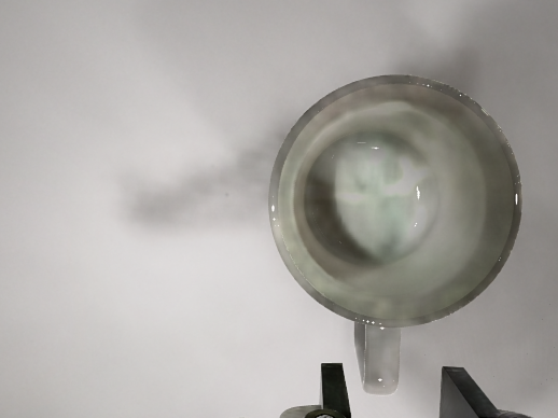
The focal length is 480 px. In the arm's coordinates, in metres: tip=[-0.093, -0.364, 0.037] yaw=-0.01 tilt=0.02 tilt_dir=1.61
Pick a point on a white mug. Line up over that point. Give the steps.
White mug: at (357, 168)
Going straight down, the gripper lands at: (378, 362)
Error right in the image ≈ -0.005 m
Error up in the image ≈ 0.080 m
Image right, in the arm's axes = (cos(yaw), sin(yaw)) = (cos(-0.01), sin(-0.01)) = (1.000, -0.010)
Image up, in the arm's axes = (-sin(yaw), cos(yaw)) = (0.010, 1.000)
Move = error right * image right + error up * image up = -0.005 * (1.000, -0.010) + 0.080 * (0.010, 1.000) = (-0.004, 0.080) m
Goal = tip + move = (-0.093, -0.364) + (-0.004, 0.080) = (-0.097, -0.284) m
Length of the move = sqrt((-0.004)^2 + 0.080^2) = 0.080 m
Lined up to begin with (within 0.02 m)? 0.080 >= 0.02, so no
